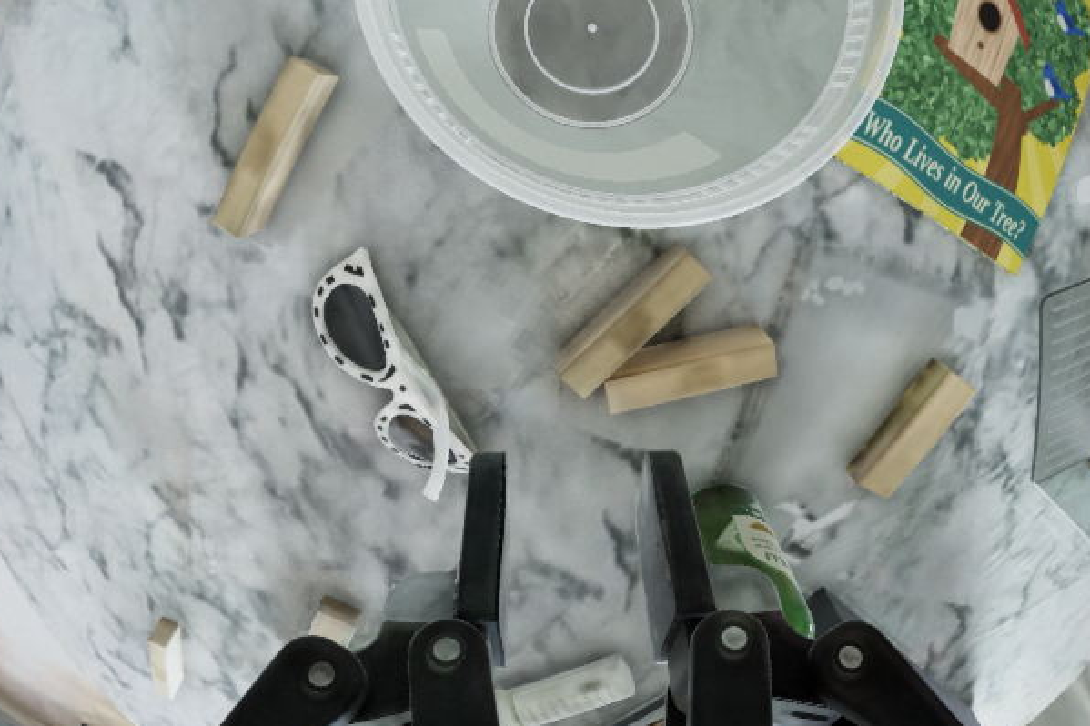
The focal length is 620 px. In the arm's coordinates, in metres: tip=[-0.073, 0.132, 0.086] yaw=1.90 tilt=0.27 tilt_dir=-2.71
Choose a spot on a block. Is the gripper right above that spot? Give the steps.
Block: pixel (668, 299)
Going straight down, the gripper lands at: (558, 277)
Gap right in the image ≈ 0.044 m
Gap up in the image ≈ -0.001 m
Image right, in the arm's axes = (cos(yaw), sin(yaw)) = (cos(1.90), sin(1.90)) = (-0.323, 0.946)
Image up, in the arm's axes = (-sin(yaw), cos(yaw)) = (-0.946, -0.323)
Move = gap right × image right + gap up × image up = 0.044 × (-0.323, 0.946) + (-0.001) × (-0.946, -0.323) = (-0.013, 0.042) m
New position = tip + move = (-0.073, 0.132) + (-0.013, 0.042) = (-0.086, 0.174) m
Length of the move = √((-0.013)² + 0.042²) = 0.044 m
Lined up (within 0.02 m)? 0.044 ≥ 0.02, so no
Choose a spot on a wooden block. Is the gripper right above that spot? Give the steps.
Wooden block: pixel (908, 439)
Going straight down, the gripper lands at: (558, 277)
Gap right in the image ≈ 0.182 m
Gap up in the image ≈ -0.076 m
Image right, in the arm's axes = (cos(yaw), sin(yaw)) = (cos(1.90), sin(1.90)) = (-0.323, 0.946)
Image up, in the arm's axes = (-sin(yaw), cos(yaw)) = (-0.946, -0.323)
Move = gap right × image right + gap up × image up = 0.182 × (-0.323, 0.946) + (-0.076) × (-0.946, -0.323) = (0.013, 0.197) m
New position = tip + move = (-0.073, 0.132) + (0.013, 0.197) = (-0.060, 0.329) m
Length of the move = √(0.013² + 0.197²) = 0.197 m
Lined up (within 0.02 m)? 0.197 ≥ 0.02, so no
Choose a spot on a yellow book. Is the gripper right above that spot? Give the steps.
Yellow book: pixel (1007, 131)
Going straight down, the gripper lands at: (558, 277)
Gap right in the image ≈ 0.217 m
Gap up in the image ≈ 0.082 m
Image right, in the arm's axes = (cos(yaw), sin(yaw)) = (cos(1.90), sin(1.90)) = (-0.323, 0.946)
Image up, in the arm's axes = (-sin(yaw), cos(yaw)) = (-0.946, -0.323)
Move = gap right × image right + gap up × image up = 0.217 × (-0.323, 0.946) + 0.082 × (-0.946, -0.323) = (-0.148, 0.179) m
New position = tip + move = (-0.073, 0.132) + (-0.148, 0.179) = (-0.221, 0.311) m
Length of the move = √((-0.148)² + 0.179²) = 0.232 m
Lined up (within 0.02 m)? 0.232 ≥ 0.02, so no
